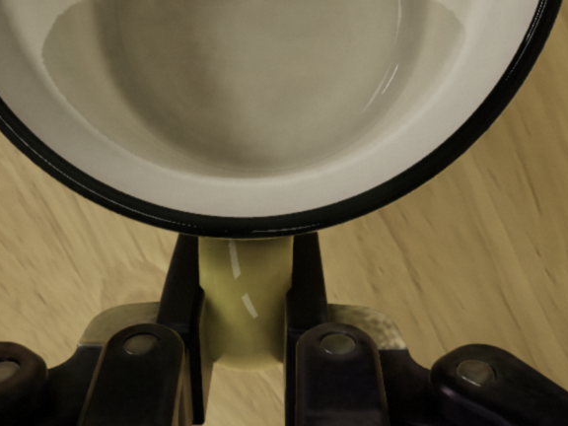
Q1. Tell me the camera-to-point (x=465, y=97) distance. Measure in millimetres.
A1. Approx. 107 millimetres

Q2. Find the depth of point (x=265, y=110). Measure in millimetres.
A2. Approx. 180 millimetres

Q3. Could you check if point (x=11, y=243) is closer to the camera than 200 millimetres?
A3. No

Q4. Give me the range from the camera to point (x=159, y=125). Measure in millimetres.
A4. Approx. 178 millimetres

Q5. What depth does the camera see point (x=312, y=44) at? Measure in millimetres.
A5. Approx. 178 millimetres

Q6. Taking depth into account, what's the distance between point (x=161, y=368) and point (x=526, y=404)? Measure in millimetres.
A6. Approx. 48 millimetres

